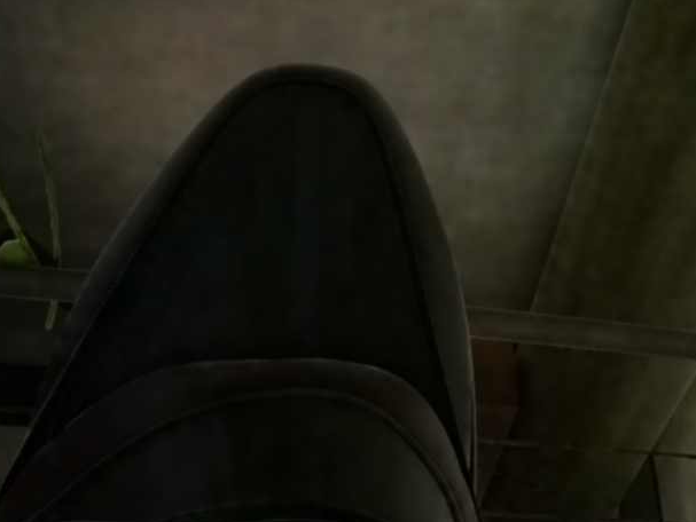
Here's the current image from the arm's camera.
Depth check: which is nearer the camera, pixel (x=594, y=223) or pixel (x=299, y=123)?
pixel (x=299, y=123)
what depth is pixel (x=272, y=332) at
approximately 20.9cm
Pixel (x=91, y=124) or pixel (x=117, y=456): which one is nearer the camera?
pixel (x=117, y=456)
